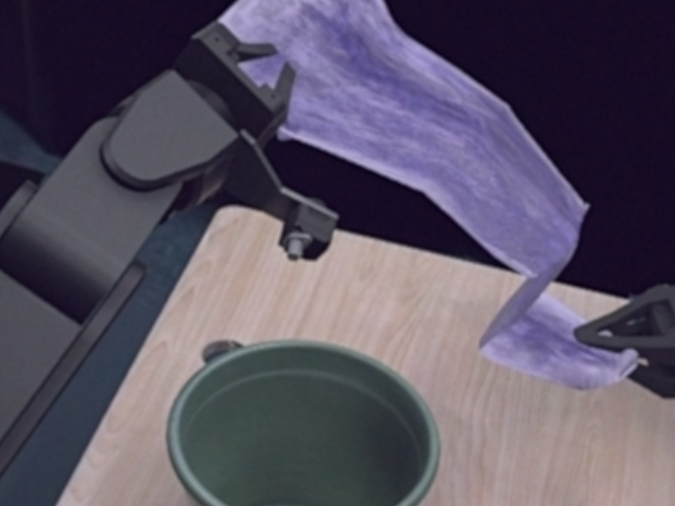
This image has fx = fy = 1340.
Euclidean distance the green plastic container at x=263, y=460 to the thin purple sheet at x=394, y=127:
0.47m
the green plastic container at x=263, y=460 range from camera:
1.23m
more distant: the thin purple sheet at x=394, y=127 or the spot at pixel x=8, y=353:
the thin purple sheet at x=394, y=127
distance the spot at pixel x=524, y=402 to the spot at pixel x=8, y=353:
0.83m
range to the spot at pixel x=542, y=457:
1.36m
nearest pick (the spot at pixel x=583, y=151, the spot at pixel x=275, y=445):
the spot at pixel x=275, y=445
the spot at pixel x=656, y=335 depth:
0.94m
